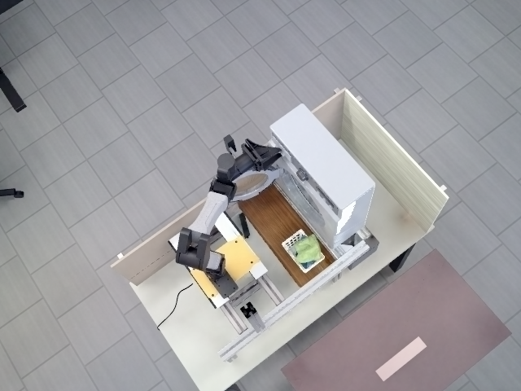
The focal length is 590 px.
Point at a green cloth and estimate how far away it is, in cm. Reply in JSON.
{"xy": [313, 252], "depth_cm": 221.8}
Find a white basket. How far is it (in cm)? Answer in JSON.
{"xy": [290, 251], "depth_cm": 227.7}
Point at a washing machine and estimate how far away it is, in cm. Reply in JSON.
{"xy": [305, 133], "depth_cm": 193.9}
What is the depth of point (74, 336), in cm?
313.4
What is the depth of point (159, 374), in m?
3.027
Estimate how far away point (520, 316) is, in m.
2.972
